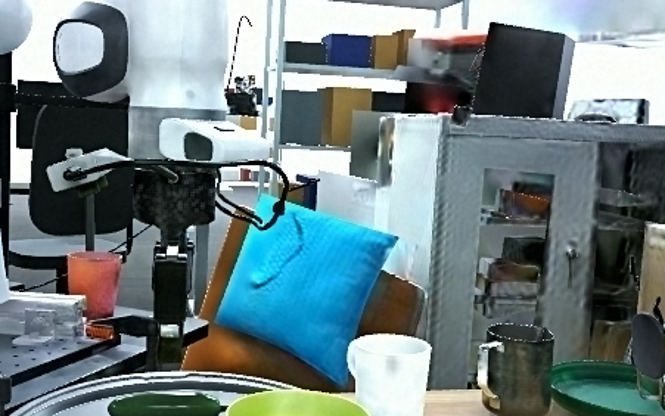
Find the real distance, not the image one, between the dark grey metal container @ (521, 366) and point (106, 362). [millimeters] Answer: 464 mm.
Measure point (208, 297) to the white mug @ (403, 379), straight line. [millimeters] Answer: 1845 mm.
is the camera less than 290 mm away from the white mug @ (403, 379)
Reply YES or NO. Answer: NO.
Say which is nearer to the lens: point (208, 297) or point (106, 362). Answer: Point (106, 362).
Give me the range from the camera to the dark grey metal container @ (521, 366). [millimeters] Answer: 799 mm.
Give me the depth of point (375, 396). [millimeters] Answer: 732 mm.
